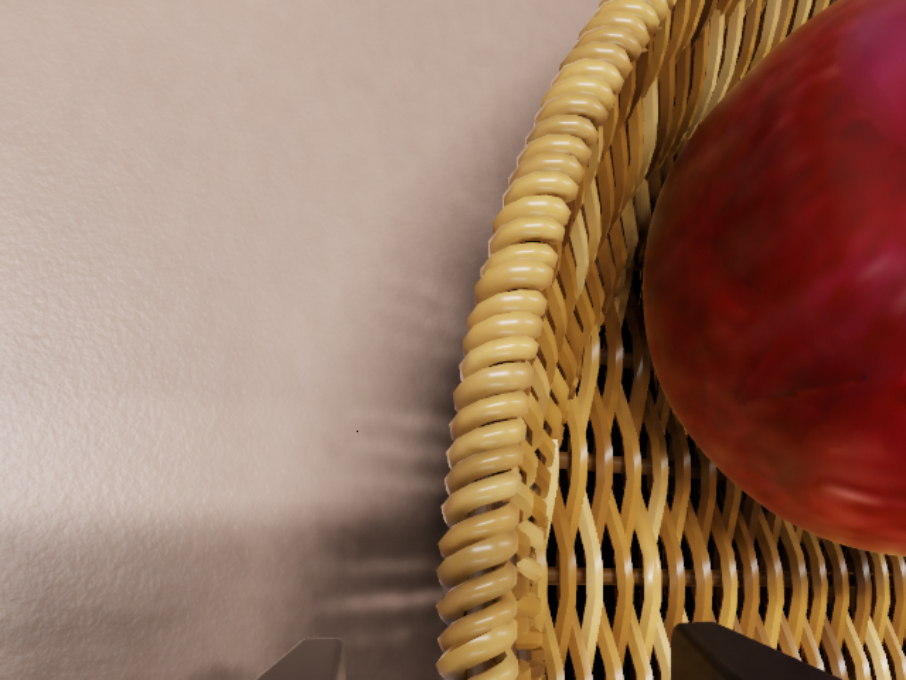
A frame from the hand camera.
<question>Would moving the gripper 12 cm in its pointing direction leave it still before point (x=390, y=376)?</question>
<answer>no</answer>
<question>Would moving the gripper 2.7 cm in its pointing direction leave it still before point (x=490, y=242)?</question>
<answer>no</answer>
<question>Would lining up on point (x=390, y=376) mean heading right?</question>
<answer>no</answer>
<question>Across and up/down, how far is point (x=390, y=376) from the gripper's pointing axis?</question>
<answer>1.1 cm to the left; 2.0 cm up</answer>
